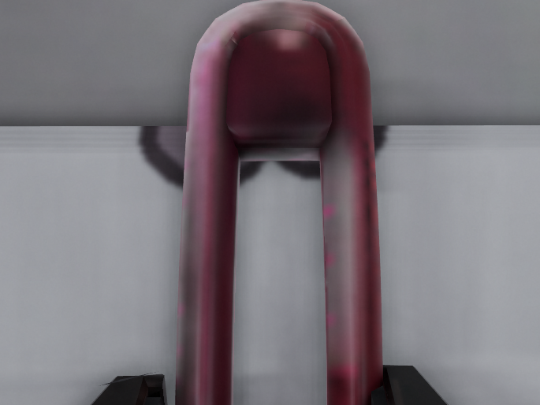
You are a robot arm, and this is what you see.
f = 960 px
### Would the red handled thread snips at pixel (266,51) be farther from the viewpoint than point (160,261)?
No

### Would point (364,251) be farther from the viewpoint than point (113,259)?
No

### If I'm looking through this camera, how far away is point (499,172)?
0.123 m

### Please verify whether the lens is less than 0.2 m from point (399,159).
Yes

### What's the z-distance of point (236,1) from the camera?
0.135 m

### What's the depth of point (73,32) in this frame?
0.134 m

